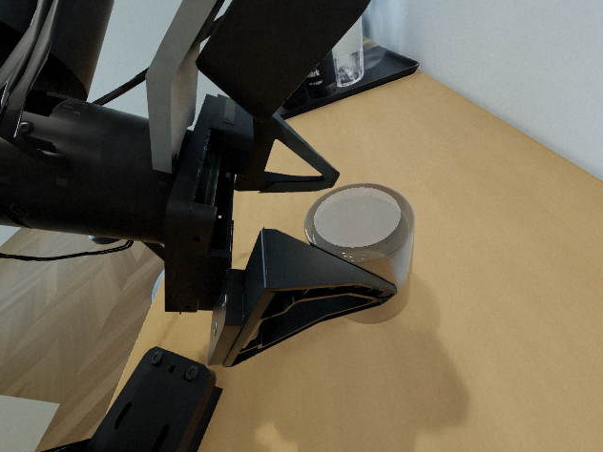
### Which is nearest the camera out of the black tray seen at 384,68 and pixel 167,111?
pixel 167,111

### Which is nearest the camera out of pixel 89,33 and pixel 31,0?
pixel 31,0

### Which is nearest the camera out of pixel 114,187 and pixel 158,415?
pixel 114,187

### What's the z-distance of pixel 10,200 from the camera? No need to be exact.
7 cm

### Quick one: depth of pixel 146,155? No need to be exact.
8 cm

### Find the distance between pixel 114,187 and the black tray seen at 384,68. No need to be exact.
63 cm

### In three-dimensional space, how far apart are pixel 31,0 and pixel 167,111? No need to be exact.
8 cm

